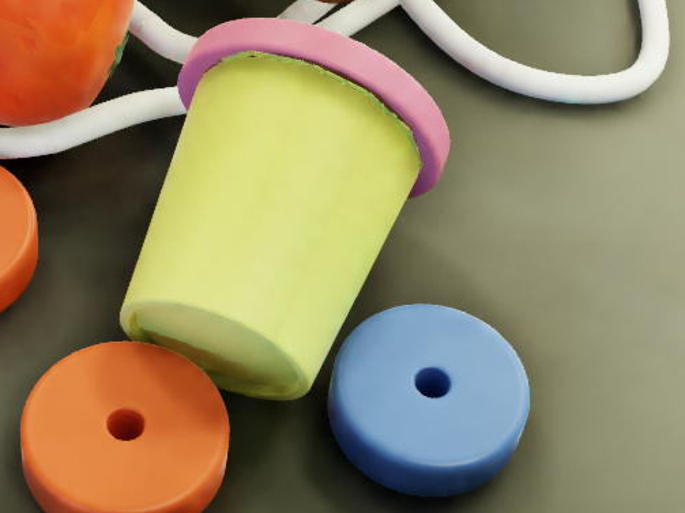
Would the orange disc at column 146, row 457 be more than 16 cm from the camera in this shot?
yes
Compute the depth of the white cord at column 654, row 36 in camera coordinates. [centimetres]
37.6
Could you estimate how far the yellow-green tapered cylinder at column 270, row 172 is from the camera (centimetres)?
29.7
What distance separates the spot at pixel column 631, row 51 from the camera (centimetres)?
38.1
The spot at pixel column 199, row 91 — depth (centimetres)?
31.6
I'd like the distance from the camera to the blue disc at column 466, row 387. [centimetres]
30.7
